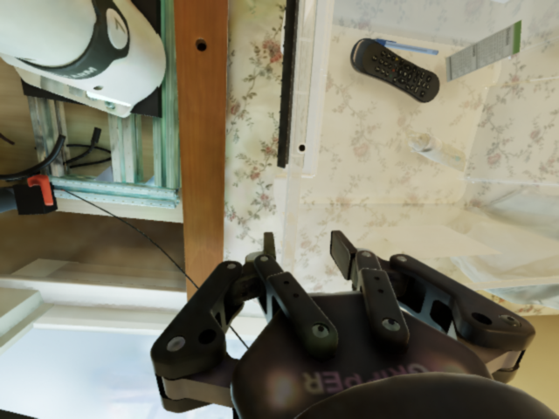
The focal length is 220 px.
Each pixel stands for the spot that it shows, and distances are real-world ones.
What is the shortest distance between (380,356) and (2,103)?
661 mm

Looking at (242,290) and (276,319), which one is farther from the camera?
(242,290)

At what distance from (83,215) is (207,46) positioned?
4.390 feet

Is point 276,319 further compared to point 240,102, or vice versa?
point 240,102

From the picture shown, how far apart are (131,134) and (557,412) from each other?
1256 mm

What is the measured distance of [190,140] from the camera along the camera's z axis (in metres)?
0.316

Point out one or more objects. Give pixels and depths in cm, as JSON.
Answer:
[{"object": "blue pen", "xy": [396, 45], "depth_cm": 39.8}, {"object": "black remote control", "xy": [392, 67], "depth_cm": 39.0}, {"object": "translucent cylinder", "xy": [413, 142], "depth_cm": 43.2}, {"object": "small carton", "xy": [472, 59], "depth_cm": 39.4}]

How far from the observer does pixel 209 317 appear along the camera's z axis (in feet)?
0.270

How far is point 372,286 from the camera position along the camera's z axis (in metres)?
0.094

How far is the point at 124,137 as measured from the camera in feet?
1.280

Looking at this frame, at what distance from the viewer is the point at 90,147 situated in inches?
15.97

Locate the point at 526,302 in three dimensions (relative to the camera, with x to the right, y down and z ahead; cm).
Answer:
(50.2, 18.9, 43.8)

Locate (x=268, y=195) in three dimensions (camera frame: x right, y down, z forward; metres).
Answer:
(-0.023, -0.031, 0.463)

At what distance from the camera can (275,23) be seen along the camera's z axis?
0.374 metres

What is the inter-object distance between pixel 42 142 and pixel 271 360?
1.795ft

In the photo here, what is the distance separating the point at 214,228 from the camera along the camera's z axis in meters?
0.363

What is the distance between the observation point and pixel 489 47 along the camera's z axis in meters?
0.373

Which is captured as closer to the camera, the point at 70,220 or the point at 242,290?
the point at 242,290
